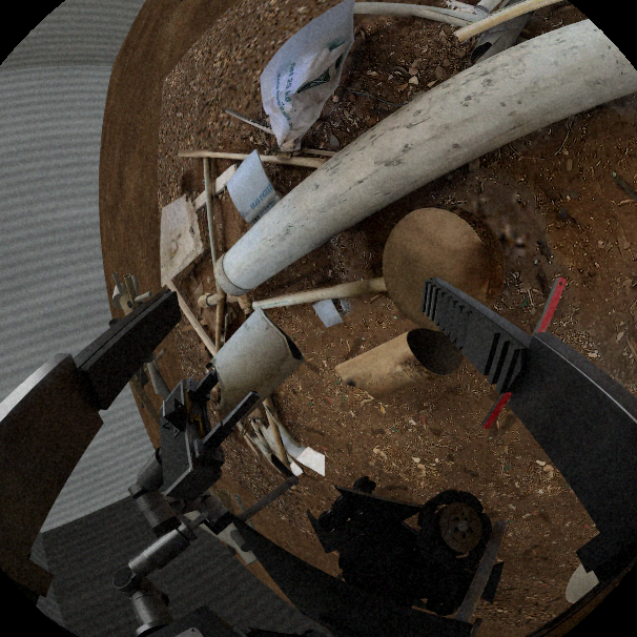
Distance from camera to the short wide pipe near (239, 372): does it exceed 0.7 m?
no
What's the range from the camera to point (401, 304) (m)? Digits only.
0.40
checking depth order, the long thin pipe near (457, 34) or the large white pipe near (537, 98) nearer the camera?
large white pipe
